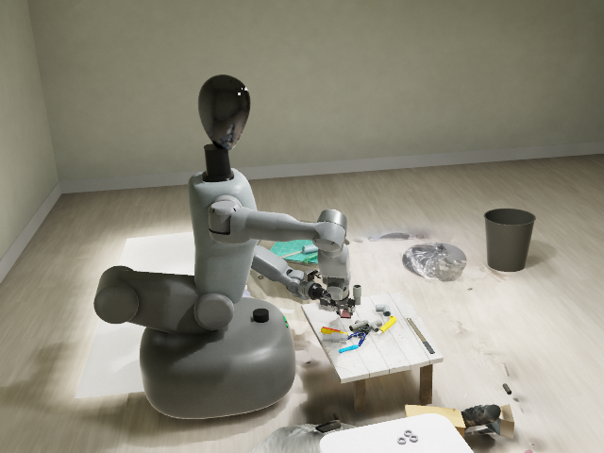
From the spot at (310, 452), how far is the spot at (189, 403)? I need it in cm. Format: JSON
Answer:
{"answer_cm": 45}
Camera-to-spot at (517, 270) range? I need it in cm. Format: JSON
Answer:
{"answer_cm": 347}
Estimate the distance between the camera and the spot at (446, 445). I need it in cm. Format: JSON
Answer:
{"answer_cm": 194}
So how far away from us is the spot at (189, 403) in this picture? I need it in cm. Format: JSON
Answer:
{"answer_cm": 234}
